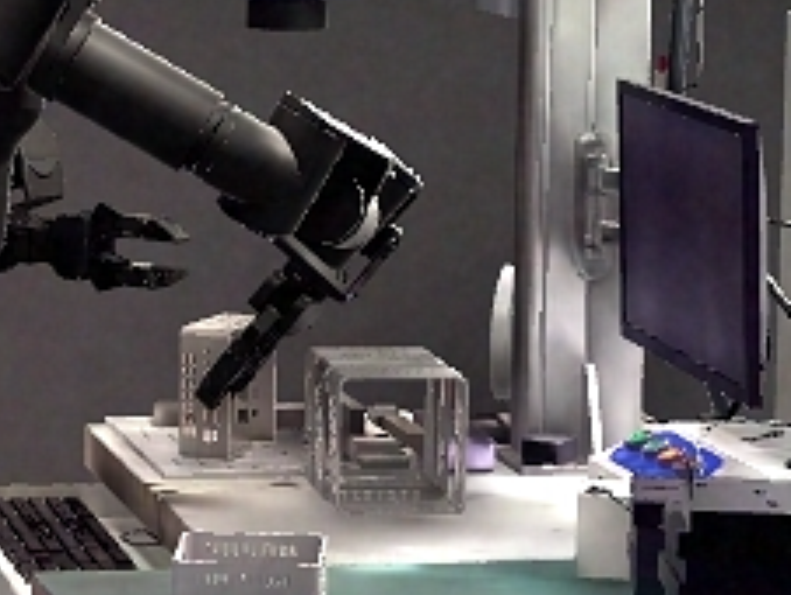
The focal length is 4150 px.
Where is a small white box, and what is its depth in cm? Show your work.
Pixel: (607, 547)
Opposite edges: (602, 479), (602, 576)
Apparent size = 576 − 479 = 97 px
True size ≈ 9.0 cm
Distance from the camera = focal length × true size / apparent size = 4150 × 9.0 / 97 = 385.1 cm
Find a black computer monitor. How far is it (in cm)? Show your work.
Pixel: (670, 141)
Opposite edges: (691, 98), (691, 373)
Apparent size = 373 − 98 = 275 px
True size ≈ 27.3 cm
Distance from the camera = focal length × true size / apparent size = 4150 × 27.3 / 275 = 412.0 cm
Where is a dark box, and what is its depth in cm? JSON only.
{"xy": [754, 523], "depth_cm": 342.9}
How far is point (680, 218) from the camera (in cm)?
409.6
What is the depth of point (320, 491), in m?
4.183
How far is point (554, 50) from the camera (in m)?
4.332
